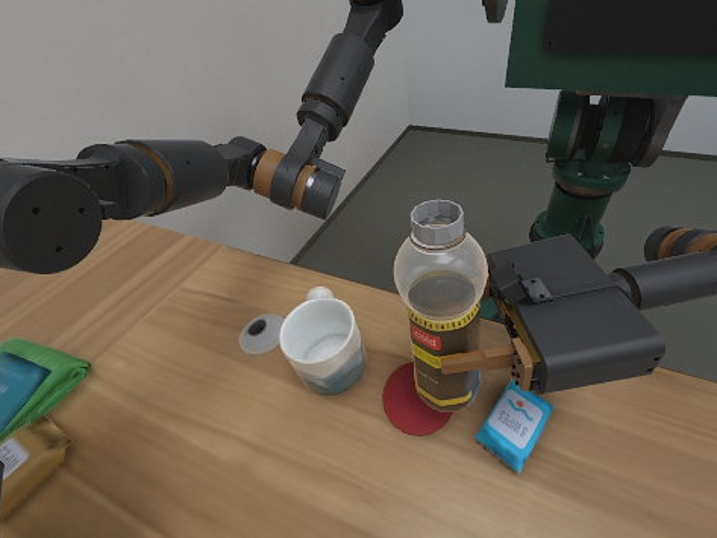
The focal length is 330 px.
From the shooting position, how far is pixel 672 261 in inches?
9.93

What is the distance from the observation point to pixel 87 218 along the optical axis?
0.658 ft

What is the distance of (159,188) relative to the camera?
0.278 m

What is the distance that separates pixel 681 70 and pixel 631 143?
112mm

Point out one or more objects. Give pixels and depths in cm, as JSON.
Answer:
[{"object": "bottle", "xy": [441, 306], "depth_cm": 22.2}, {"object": "small blue package", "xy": [514, 438], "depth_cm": 33.9}, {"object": "mug", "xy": [329, 359], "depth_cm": 37.3}, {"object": "green packet", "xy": [8, 382], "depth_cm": 52.0}]

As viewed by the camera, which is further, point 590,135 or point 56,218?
point 590,135

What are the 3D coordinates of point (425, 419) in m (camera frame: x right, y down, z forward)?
(0.085, 0.179, 0.391)

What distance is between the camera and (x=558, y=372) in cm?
22.1

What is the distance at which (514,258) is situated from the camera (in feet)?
0.992

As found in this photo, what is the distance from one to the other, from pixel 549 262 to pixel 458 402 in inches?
6.40

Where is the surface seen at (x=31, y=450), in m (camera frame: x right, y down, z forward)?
(-0.359, 0.204, 0.444)

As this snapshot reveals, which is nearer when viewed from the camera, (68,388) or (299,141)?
(299,141)

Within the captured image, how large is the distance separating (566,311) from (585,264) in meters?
0.062

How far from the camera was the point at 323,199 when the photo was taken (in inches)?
17.27

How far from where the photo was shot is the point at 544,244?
0.304 meters

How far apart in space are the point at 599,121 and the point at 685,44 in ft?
0.463

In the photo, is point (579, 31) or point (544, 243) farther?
point (579, 31)

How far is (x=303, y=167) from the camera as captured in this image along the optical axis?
0.445 meters
